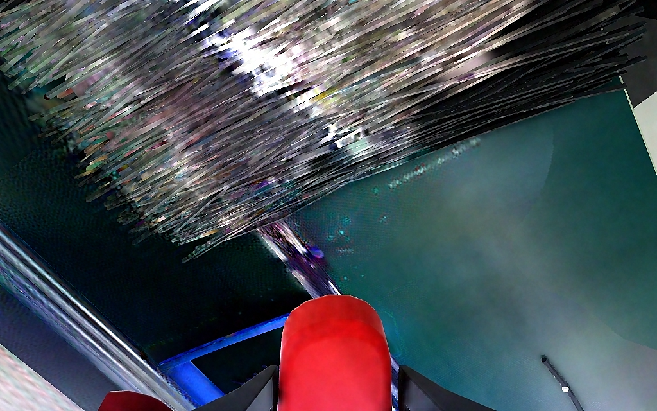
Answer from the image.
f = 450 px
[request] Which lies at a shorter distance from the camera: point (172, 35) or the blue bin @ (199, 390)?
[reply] Point (172, 35).
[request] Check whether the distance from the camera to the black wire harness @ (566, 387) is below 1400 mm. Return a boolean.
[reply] True
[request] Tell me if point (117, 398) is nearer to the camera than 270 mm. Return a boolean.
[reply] True
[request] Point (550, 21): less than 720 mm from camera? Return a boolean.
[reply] True
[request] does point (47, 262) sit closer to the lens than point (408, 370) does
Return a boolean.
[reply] False
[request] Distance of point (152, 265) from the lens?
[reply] 662 mm.
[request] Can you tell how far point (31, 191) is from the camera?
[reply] 619 mm.
